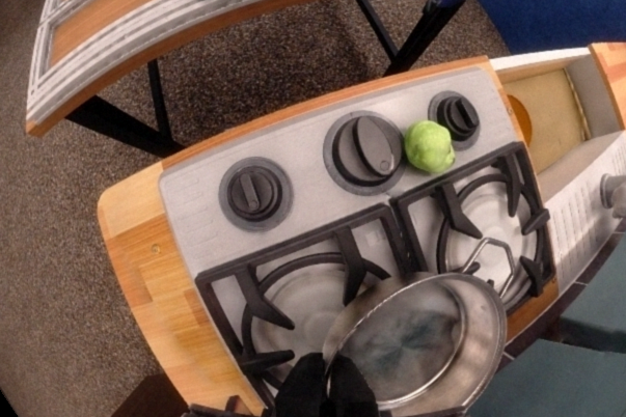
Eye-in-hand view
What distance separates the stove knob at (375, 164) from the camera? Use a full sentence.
The stove knob at (375, 164) appears at a camera distance of 15.7 centimeters.
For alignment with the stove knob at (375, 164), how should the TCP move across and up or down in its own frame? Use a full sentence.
It's 2.7 centimeters right and 10.3 centimeters up in the gripper's frame.
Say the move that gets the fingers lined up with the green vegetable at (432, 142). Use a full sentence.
The planar move that aligns the end effector with the green vegetable at (432, 142) is 6.2 centimeters right and 11.5 centimeters up.
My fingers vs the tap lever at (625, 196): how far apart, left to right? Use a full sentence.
With respect to the gripper tips, the lateral displacement of the tap lever at (625, 196) is 34.1 centimeters right.
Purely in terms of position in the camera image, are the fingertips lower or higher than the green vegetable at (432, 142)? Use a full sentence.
The fingertips are lower in the camera image.
